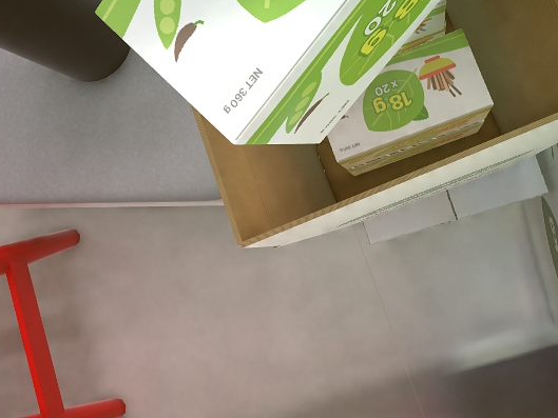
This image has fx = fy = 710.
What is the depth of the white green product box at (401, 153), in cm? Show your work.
True size ≈ 13.8 cm
Opposite edges: (350, 173), (480, 125)
Size in pixels = √((480 − 350)² + (173 − 125)²) = 139 px
Distance from the camera = focal length × true size / size in pixels = 710 × 13.8 / 139 = 70.5 cm
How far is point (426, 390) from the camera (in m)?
1.105
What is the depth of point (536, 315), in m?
1.070
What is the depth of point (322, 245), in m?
1.168
